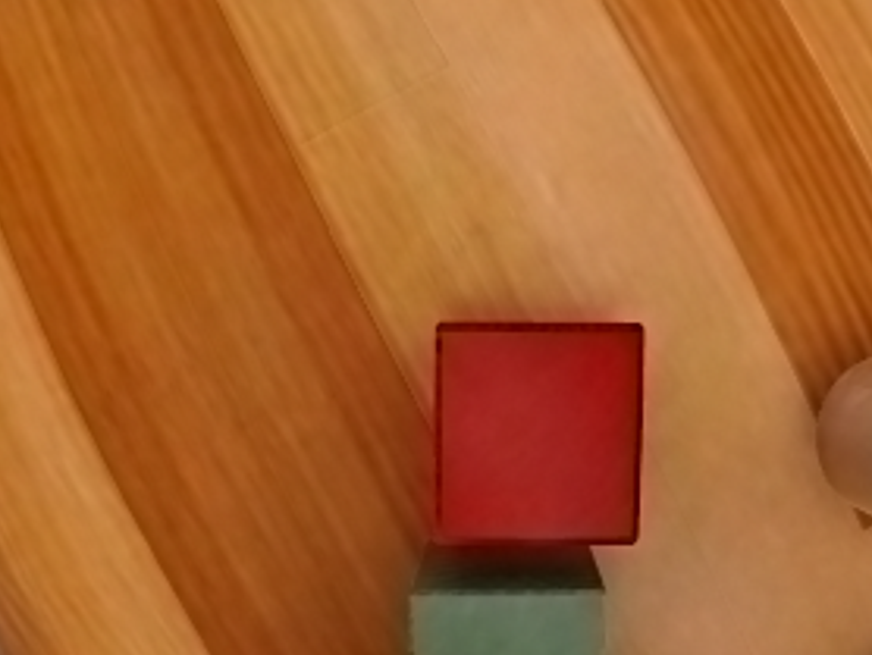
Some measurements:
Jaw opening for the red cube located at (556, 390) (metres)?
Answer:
0.029
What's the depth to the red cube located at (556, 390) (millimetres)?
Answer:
114
